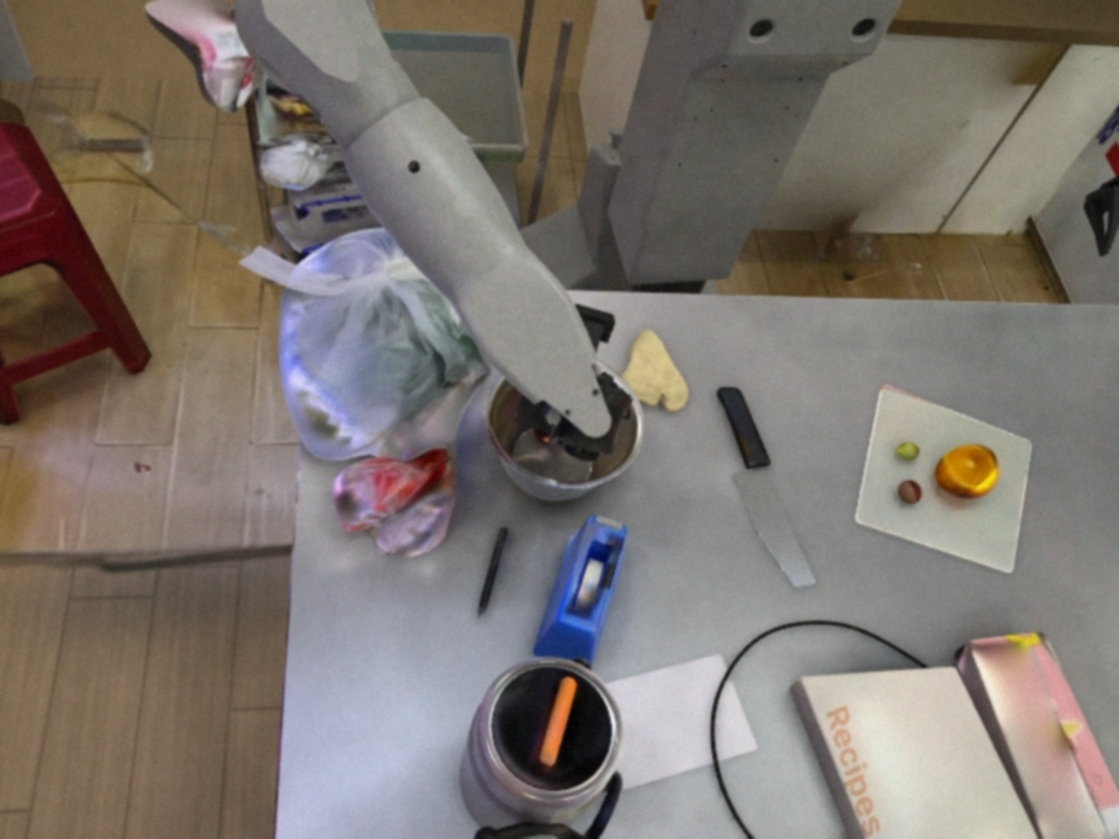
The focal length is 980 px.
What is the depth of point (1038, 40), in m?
2.086
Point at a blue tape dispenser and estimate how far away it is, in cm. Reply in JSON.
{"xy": [587, 567], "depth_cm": 101.0}
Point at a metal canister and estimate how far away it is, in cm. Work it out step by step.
Position in the image: (539, 743)
Edges: (465, 747), (622, 747)
Apparent size = 622 - 465 = 157 px
Actual size: about 14.0 cm
Depth = focal length * actual size / apparent size = 980 * 14.0 / 157 = 87.4 cm
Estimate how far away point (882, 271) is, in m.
2.523
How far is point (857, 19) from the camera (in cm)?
104.7
